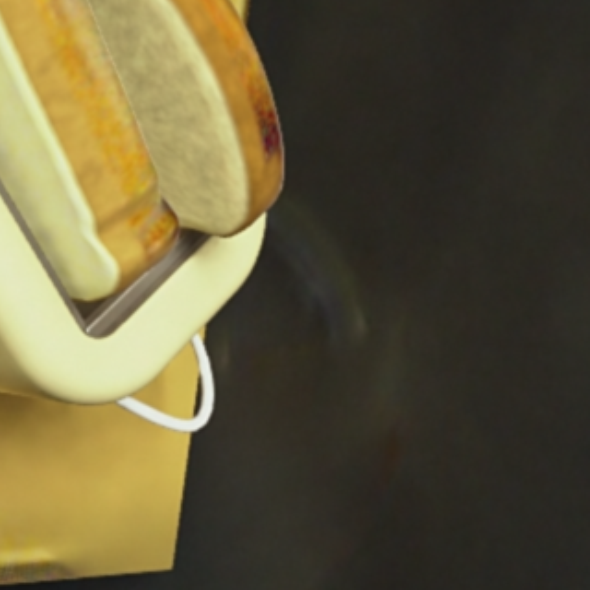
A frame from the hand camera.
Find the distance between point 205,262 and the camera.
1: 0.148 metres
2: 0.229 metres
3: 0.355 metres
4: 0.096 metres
3: 0.355 metres
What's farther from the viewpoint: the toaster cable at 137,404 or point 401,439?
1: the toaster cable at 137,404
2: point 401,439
2: point 401,439
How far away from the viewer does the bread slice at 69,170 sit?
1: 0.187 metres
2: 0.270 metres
2: 0.270 metres
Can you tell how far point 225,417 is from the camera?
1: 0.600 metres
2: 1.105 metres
1: 0.600 metres
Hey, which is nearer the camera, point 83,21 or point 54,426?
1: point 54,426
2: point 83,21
2: point 83,21
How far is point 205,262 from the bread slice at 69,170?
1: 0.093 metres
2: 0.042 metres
1: 0.093 metres
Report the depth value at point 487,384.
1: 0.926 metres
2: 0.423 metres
2: 0.423 metres
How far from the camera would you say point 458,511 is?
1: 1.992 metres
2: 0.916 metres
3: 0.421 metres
3: 0.421 metres
